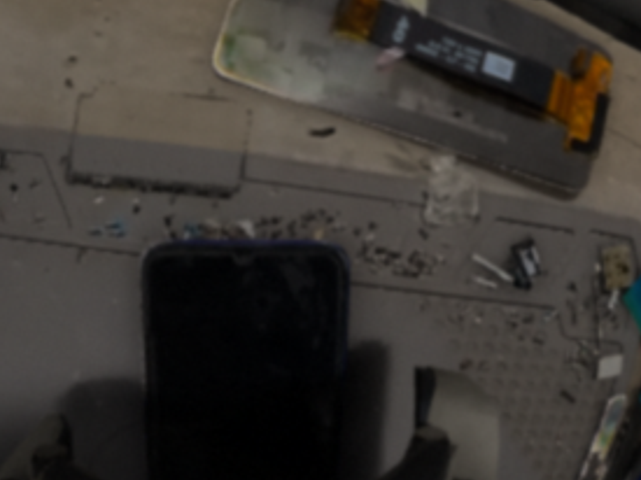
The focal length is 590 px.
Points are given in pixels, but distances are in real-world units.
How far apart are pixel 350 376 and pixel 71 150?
140mm

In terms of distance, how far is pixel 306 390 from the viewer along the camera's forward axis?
0.215 metres

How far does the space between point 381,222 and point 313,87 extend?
0.057m

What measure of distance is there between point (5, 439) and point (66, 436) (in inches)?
4.08

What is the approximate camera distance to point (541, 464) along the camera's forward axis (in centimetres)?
24.7

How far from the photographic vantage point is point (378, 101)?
216mm

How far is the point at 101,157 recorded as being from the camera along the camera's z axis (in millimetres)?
207

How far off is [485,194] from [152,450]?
16.5 centimetres

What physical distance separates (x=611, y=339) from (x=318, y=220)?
145mm

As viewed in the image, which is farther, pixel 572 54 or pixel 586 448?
pixel 586 448

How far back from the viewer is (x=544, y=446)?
246 millimetres

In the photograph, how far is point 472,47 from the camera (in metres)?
0.216

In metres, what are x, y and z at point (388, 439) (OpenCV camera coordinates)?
(0.029, 0.082, 0.235)

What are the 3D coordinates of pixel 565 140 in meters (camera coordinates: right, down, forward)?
(0.101, -0.040, 0.226)

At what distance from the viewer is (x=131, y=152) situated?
0.683ft

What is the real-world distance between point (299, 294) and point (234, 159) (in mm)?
55

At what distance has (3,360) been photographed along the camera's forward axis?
0.210 meters

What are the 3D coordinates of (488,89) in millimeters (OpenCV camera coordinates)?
(67, -59, 221)

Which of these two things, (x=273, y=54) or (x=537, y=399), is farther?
(x=537, y=399)

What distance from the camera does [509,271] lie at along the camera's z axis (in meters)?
0.229

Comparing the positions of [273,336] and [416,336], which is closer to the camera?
[273,336]
